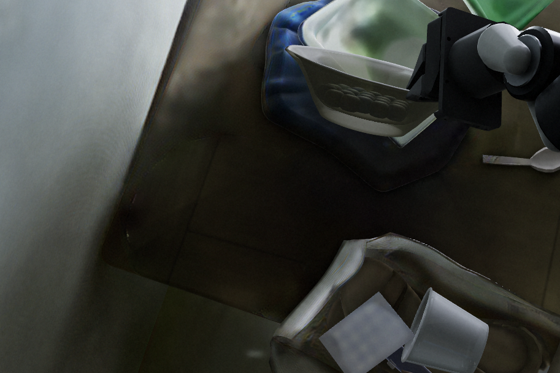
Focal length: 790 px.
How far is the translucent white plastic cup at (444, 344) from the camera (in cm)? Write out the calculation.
True size ≈ 7.0 cm
Edges: (436, 368), (459, 306)
Size in the image = √((459 - 436)² + (368 - 306)²) = 66 px
Depth = focal length · true size / size in the image = 790 · 7.0 / 66 = 83.8 cm
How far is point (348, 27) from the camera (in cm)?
104.2
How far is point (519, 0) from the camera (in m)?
1.014
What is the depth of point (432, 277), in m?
0.971
